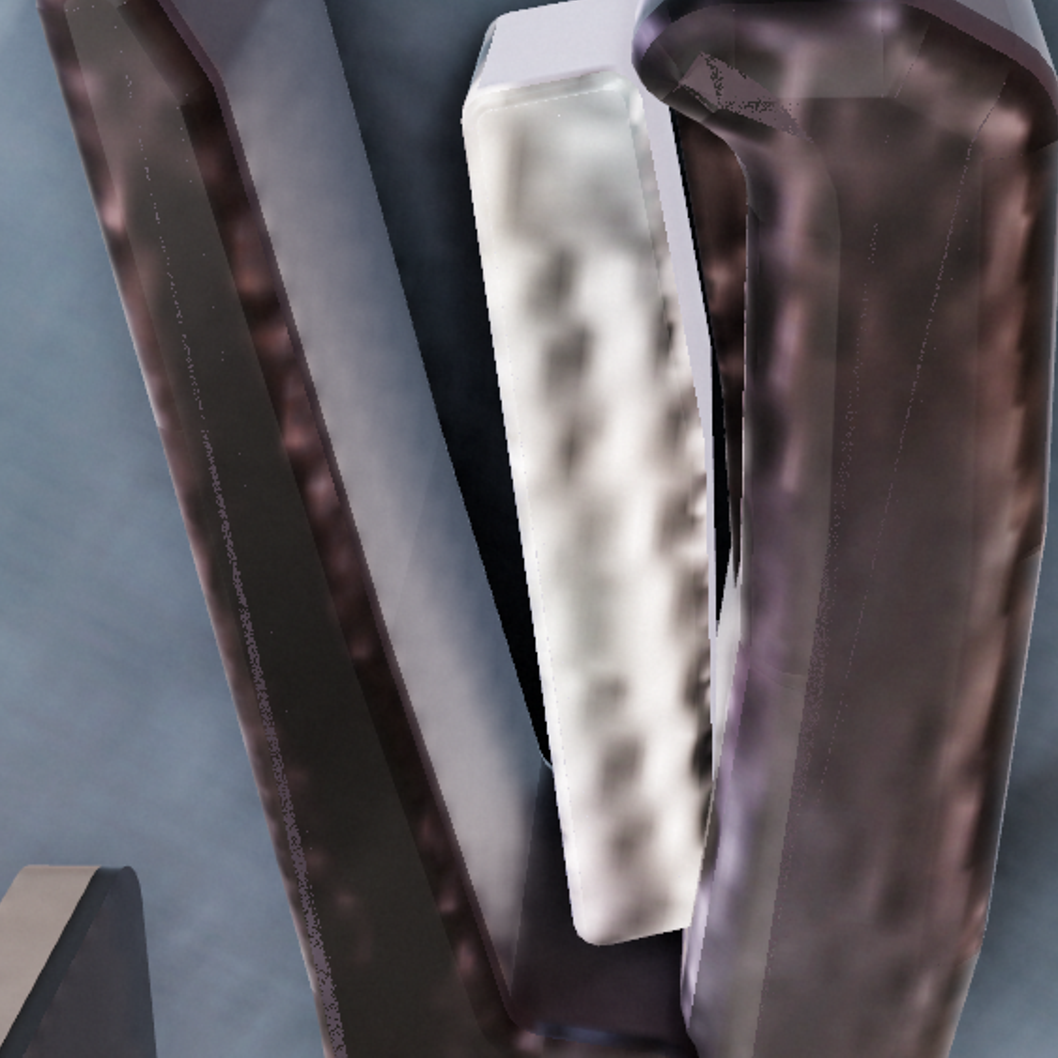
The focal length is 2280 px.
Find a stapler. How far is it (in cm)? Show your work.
Position in the image: (423, 799)
Edges: (160, 439), (1050, 439)
Size in the image = 1050 - 160 = 890 px
Actual size ~ 5.2 cm
Depth = focal length * actual size / size in the image = 2280 * 5.2 / 890 = 13.3 cm
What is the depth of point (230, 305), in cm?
12.7
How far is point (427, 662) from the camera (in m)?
0.147
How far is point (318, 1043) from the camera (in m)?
0.193
